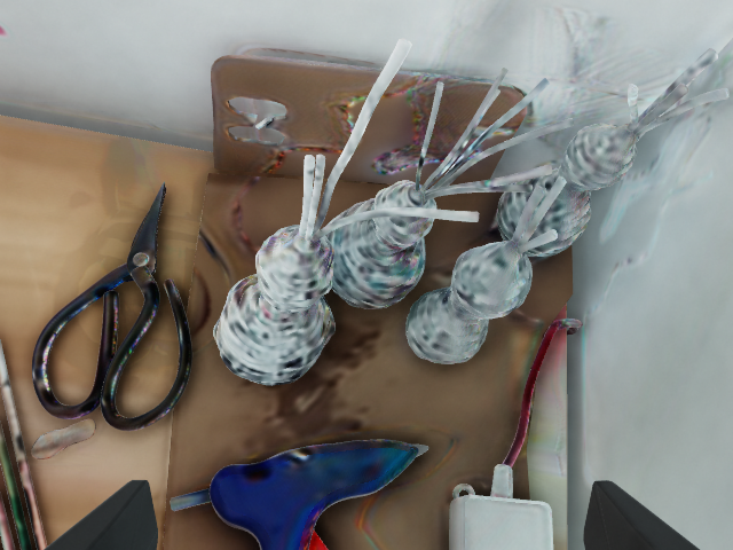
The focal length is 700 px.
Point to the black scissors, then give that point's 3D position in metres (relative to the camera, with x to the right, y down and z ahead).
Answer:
(109, 361), at (-0.148, 0.050, 0.402)

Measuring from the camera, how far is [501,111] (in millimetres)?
419

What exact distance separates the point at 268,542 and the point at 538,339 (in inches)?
8.23

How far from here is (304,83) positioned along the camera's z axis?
0.398 m

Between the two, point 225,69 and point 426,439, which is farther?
point 426,439

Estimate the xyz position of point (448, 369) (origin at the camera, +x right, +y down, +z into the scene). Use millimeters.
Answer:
(51, 59, 433)

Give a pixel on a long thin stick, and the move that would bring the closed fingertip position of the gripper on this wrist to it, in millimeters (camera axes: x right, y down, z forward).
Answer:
(17, 434), offset (-190, 46, 256)

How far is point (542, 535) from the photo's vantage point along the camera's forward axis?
37.8 cm

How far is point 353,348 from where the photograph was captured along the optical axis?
42.8 centimetres

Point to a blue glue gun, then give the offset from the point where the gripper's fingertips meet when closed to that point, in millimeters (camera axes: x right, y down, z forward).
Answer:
(249, 494), offset (-62, 74, 242)

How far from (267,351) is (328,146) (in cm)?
14.3

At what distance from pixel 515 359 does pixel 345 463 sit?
133mm

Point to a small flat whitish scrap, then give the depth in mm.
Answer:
[46, 449], 381 mm

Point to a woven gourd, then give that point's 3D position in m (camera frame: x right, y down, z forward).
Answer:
[267, 307], at (-0.052, 0.017, 0.368)

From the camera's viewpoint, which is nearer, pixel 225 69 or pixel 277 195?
pixel 225 69

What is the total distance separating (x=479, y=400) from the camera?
42.8 centimetres

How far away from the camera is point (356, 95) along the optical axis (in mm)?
407

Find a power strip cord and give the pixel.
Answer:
(518, 445)

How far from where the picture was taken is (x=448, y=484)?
406mm

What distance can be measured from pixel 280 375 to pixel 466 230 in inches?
6.59

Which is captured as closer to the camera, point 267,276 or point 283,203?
point 267,276

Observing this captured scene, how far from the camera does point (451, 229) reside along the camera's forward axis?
47.1 cm

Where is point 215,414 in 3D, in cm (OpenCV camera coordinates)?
(-8.7, 8.0, 40.1)
